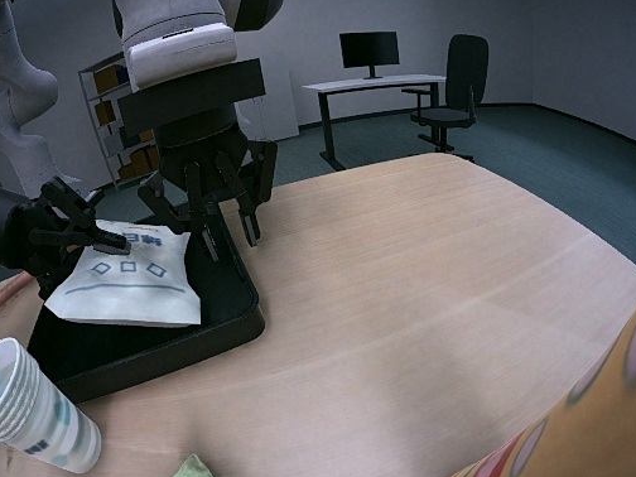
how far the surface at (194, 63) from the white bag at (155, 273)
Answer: Around 18.1 cm.
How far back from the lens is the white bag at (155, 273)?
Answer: Around 23.0 cm.
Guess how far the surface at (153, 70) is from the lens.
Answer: Around 12.0 cm.
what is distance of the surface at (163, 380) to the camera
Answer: Around 19.5 cm.
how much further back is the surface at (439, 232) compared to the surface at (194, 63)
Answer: Around 17.9 cm.
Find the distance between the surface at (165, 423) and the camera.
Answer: Around 16.2 cm.
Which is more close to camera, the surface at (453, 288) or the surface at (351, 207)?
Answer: The surface at (453, 288).
